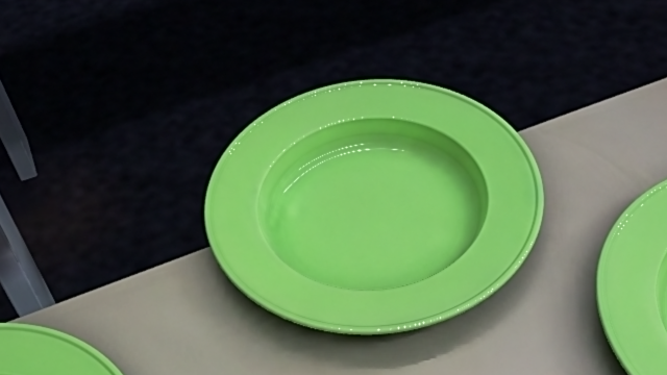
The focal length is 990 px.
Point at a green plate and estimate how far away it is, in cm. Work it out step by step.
Pixel: (346, 169)
Opposite edges: (204, 206), (543, 206)
Span in the image = 543 - 204 = 339 px
Physical span: about 12.6 cm
Distance = focal length * physical span / span in the image = 990 * 12.6 / 339 = 36.8 cm
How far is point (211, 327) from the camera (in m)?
0.362
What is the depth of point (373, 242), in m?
0.375
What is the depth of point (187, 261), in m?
0.382
